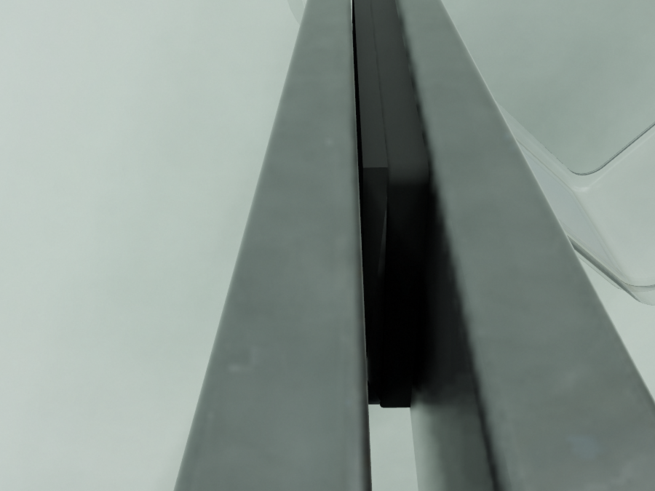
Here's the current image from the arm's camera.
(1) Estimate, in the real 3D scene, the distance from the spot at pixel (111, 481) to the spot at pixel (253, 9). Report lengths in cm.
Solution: About 29.6 cm.
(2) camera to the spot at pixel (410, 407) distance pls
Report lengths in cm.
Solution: About 6.2 cm.
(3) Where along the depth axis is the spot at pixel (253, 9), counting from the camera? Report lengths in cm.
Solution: About 21.6 cm.
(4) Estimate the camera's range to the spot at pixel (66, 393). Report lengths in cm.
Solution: About 32.5 cm.
